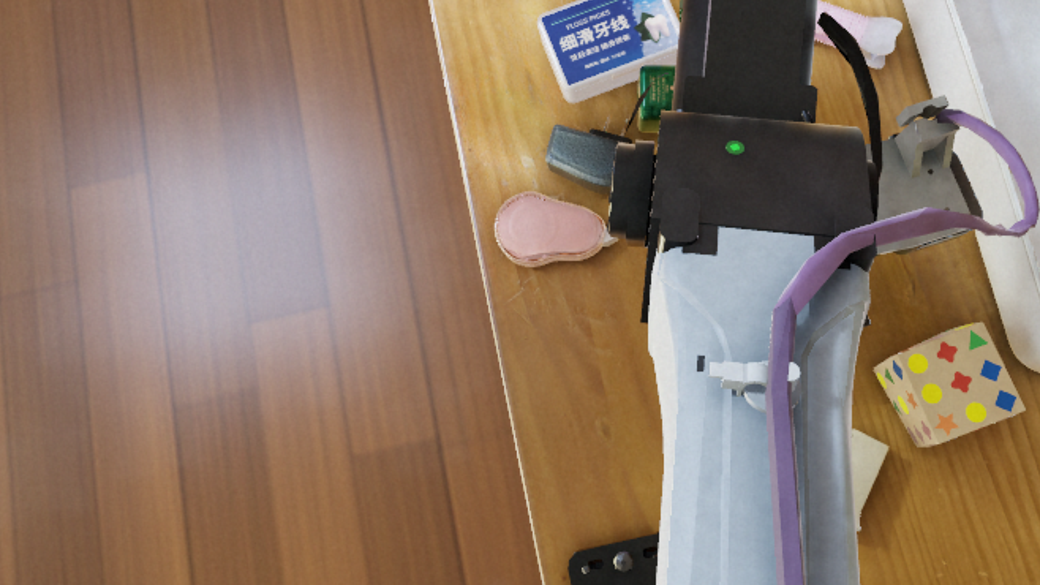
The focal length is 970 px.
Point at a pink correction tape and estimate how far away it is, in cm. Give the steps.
Pixel: (549, 220)
Endpoints: (495, 234), (601, 219)
Size in pixels = sqrt((601 - 495)**2 + (234 - 219)**2) = 107 px
True size ~ 7.3 cm
Depth = focal length * true size / size in pixels = 970 * 7.3 / 107 = 66.2 cm
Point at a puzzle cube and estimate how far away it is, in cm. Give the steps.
Pixel: (957, 386)
Endpoints: (896, 412), (1003, 362)
Size in pixels = sqrt((1003 - 896)**2 + (412 - 362)**2) = 118 px
True size ~ 7.4 cm
Depth = focal length * true size / size in pixels = 970 * 7.4 / 118 = 60.8 cm
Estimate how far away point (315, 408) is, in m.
1.394
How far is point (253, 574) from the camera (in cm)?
134.4
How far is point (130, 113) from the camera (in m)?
1.525
